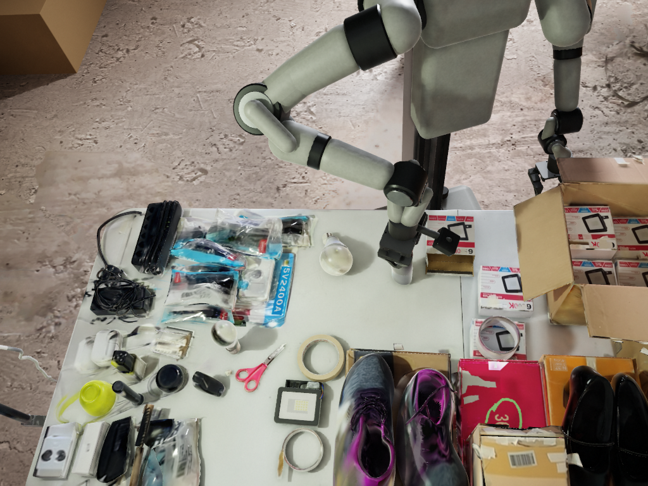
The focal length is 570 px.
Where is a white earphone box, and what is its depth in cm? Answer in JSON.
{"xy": [53, 460], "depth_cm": 113.9}
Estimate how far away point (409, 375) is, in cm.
106.3
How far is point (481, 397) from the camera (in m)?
1.041
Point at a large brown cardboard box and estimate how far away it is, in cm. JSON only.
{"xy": [548, 232], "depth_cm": 112.3}
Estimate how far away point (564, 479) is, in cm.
82.0
